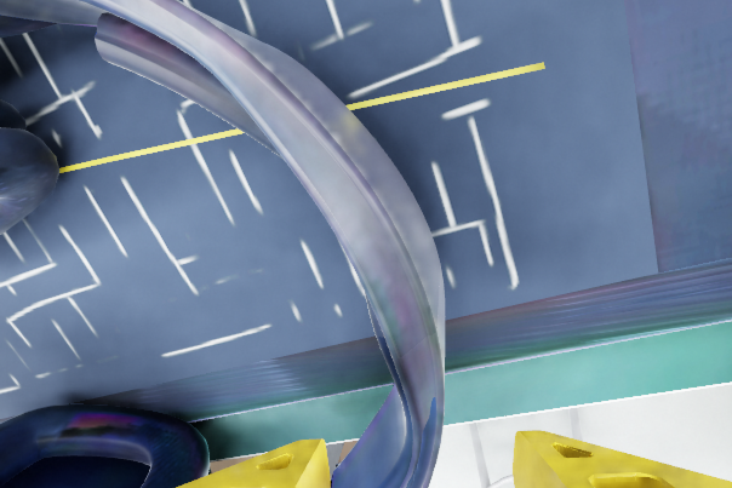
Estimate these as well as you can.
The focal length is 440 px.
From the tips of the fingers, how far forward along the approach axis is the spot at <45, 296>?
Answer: 2.8 in.
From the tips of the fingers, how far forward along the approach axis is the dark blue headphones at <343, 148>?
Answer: 0.4 in.
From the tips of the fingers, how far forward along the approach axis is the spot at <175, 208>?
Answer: 2.5 in.
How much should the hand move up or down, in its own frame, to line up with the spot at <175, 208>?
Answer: 1.5 in up.
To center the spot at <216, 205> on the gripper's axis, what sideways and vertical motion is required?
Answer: 2.3 in left; 1.5 in up.
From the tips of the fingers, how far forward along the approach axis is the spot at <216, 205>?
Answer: 2.4 in.
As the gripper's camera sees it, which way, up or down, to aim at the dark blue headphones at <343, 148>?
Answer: Up.
